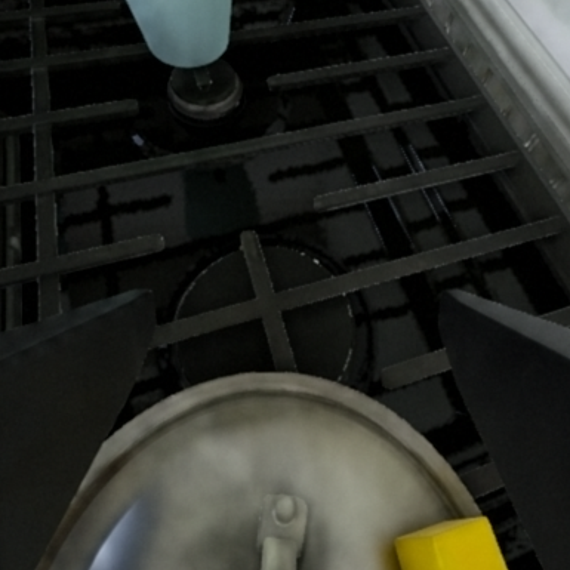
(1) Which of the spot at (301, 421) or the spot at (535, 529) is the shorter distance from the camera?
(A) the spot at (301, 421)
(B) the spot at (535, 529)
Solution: (B) the spot at (535, 529)
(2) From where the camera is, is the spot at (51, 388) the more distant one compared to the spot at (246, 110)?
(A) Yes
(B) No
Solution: (B) No
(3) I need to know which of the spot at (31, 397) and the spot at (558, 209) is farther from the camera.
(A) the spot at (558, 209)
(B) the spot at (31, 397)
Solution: (A) the spot at (558, 209)
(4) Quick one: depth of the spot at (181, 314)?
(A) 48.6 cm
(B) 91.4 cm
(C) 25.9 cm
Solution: (C) 25.9 cm
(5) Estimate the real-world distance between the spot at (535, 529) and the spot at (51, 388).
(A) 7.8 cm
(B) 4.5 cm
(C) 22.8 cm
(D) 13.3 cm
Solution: (A) 7.8 cm
